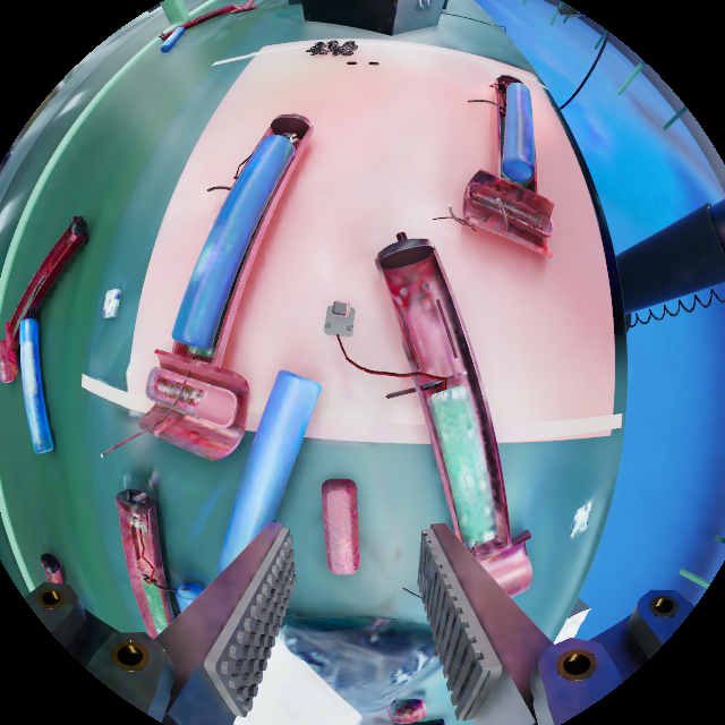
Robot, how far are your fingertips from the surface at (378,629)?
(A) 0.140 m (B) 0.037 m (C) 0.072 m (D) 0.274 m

(A) 0.140 m

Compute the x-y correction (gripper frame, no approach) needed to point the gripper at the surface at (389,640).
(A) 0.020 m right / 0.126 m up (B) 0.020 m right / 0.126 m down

(B) 0.020 m right / 0.126 m down

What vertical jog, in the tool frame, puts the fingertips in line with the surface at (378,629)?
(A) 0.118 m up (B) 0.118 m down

(B) 0.118 m down

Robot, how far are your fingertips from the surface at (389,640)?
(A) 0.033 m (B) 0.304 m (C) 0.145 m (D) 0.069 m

(C) 0.145 m

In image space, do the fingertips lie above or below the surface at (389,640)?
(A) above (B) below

(A) above

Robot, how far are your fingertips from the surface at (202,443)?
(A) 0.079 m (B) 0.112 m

(B) 0.112 m

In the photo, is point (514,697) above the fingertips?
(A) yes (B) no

(B) no

